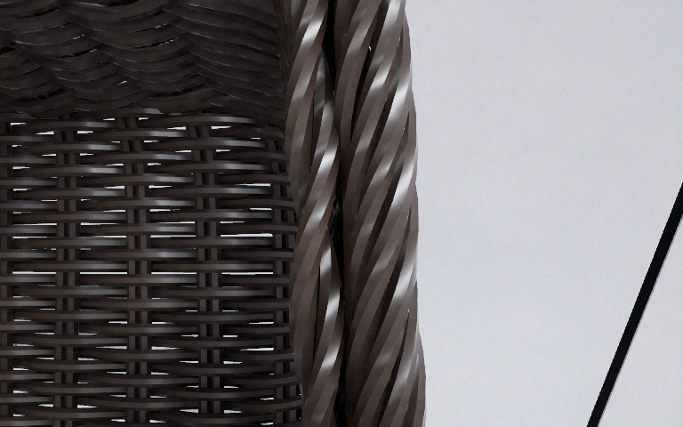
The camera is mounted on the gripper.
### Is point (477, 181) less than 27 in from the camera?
Yes

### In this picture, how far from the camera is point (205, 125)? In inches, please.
Around 8.2 in.

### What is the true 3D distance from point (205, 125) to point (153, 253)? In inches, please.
Looks like 1.4 in.

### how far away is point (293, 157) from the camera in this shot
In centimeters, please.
Its depth is about 10.0 cm.

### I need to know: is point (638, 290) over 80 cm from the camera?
No

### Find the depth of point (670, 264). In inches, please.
Roughly 14.7 in from the viewpoint.

